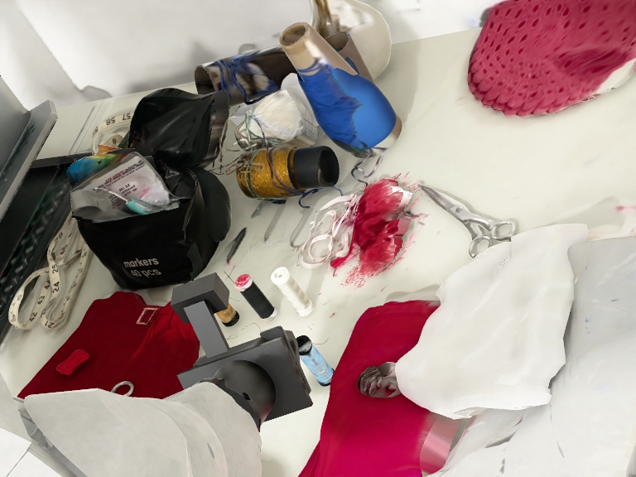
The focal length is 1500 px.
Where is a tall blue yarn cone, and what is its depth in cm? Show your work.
Location: (337, 93)
Opposite edges: (313, 112), (355, 70)
Apparent size = sqrt((355 - 313)**2 + (112 - 70)**2) = 59 px
Real size ~ 6.4 cm
Distance = focal length * real size / apparent size = 1500 * 6.4 / 59 = 162.7 cm
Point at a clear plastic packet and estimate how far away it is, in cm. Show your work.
Location: (127, 170)
Opposite edges: (72, 187), (159, 175)
Apparent size = sqrt((159 - 72)**2 + (187 - 175)**2) = 88 px
Real size ~ 9.7 cm
Distance = focal length * real size / apparent size = 1500 * 9.7 / 88 = 165.3 cm
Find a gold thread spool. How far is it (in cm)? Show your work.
Location: (291, 161)
Opposite edges: (272, 168), (339, 168)
Apparent size = 339 - 272 = 67 px
Real size ~ 7.4 cm
Distance = focal length * real size / apparent size = 1500 * 7.4 / 67 = 165.7 cm
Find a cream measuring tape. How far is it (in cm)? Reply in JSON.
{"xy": [53, 272], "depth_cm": 177.4}
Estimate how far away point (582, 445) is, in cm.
118.7
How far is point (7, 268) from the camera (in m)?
1.850
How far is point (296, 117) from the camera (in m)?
1.686
